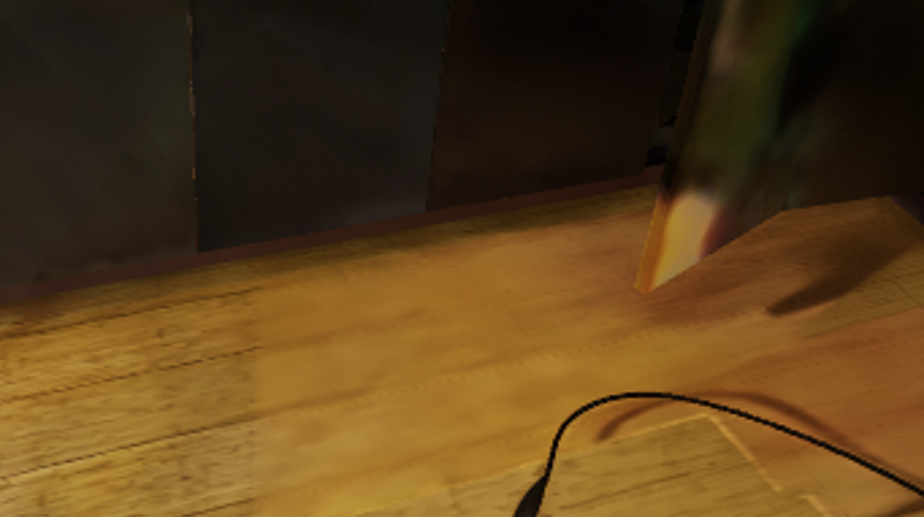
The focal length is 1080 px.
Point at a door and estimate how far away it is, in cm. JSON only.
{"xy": [323, 31], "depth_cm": 159.2}
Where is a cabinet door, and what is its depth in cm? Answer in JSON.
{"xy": [90, 101], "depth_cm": 152.5}
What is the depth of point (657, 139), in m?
2.054
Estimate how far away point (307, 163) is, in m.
1.712
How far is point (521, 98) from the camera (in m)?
1.790
